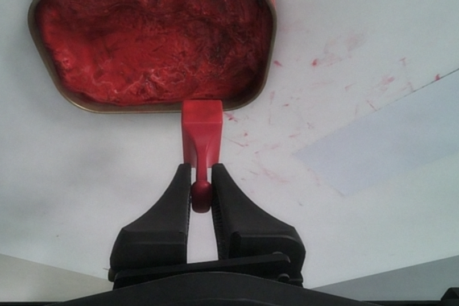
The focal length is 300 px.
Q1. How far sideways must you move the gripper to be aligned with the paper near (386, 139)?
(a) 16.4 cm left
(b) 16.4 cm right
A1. (b)

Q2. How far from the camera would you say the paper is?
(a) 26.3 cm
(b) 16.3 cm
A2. (a)

